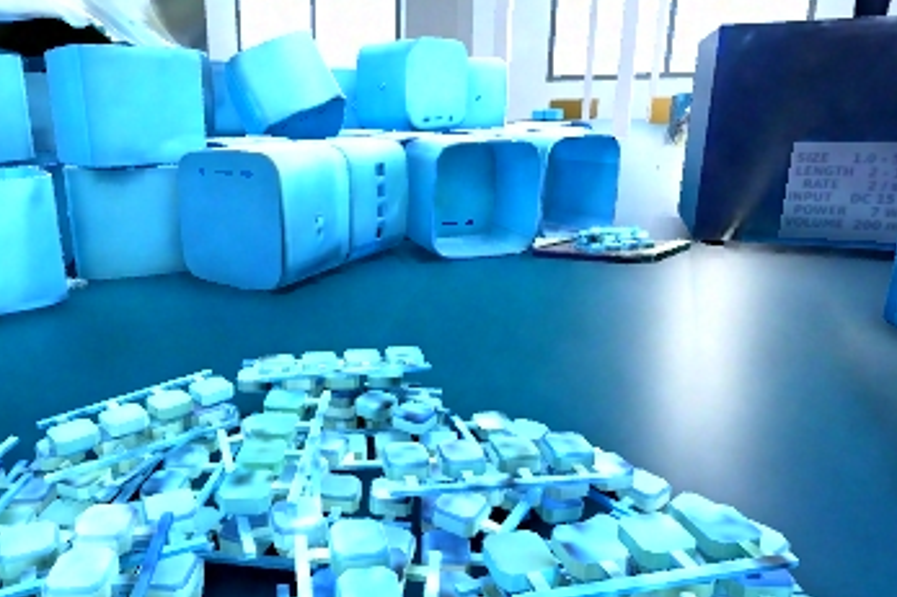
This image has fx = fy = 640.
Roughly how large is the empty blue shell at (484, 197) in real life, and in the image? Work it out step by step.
Actual span ≈ 8.6 cm
Edges: (409, 197), (539, 197)
Apparent span = 539 - 409 = 130 px
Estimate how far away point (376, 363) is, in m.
0.20
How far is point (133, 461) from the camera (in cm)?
16.9
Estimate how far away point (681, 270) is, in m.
0.38
